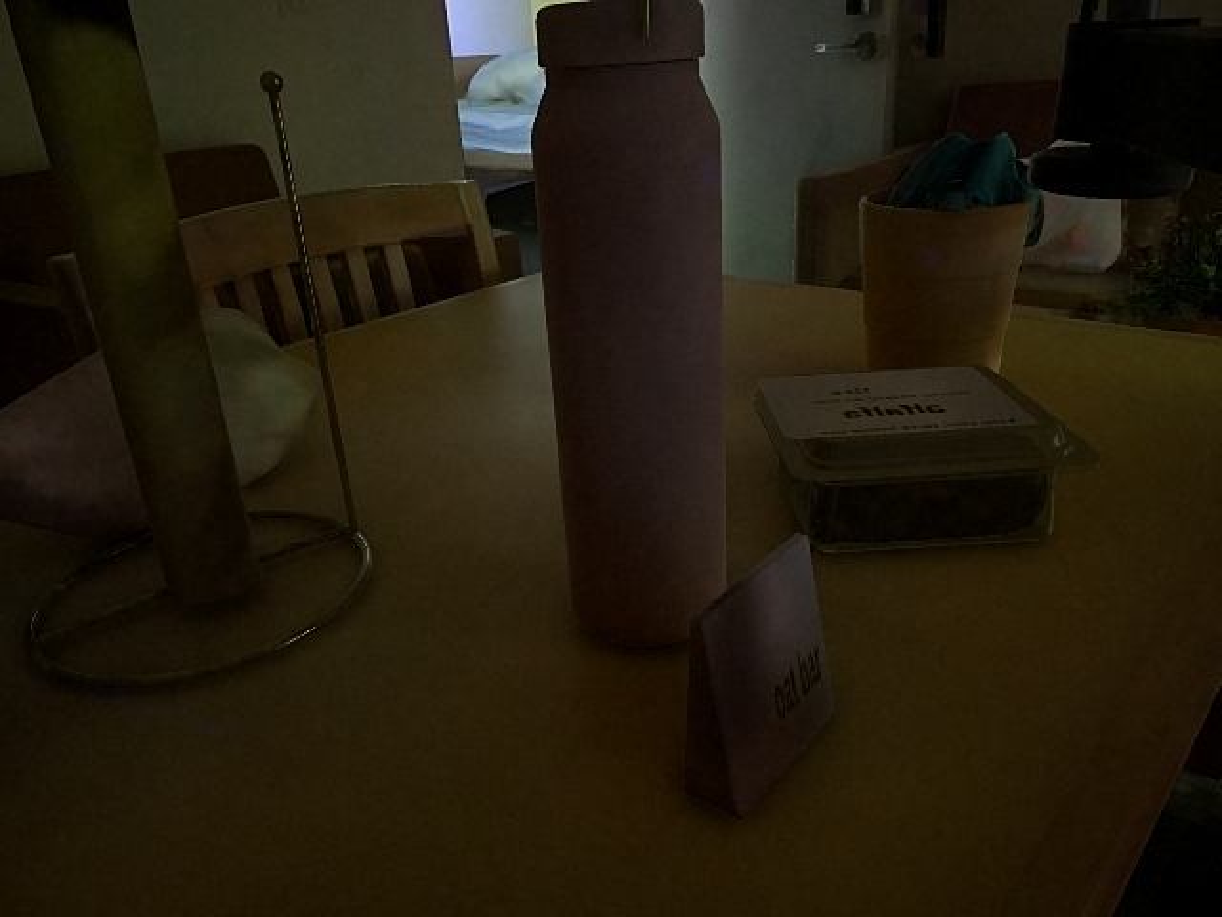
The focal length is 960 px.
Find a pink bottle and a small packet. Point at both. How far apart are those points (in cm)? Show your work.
Pink bottle: at (634, 321), depth ≈ 34.8 cm
Small packet: at (736, 702), depth ≈ 31.0 cm
Difference across the image ≈ 13.2 cm
Depth difference = 34.8 − 31.0 = 3.8 cm
Distance = √(difference across the image² + depth difference²) = √(13.2² + 3.8²) = 13.7 cm
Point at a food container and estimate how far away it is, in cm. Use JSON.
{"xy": [940, 524], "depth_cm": 46.4}
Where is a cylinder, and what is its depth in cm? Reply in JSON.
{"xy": [132, 298], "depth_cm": 39.2}
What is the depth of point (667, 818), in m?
0.319
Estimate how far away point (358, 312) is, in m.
1.024
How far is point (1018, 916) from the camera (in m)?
0.277
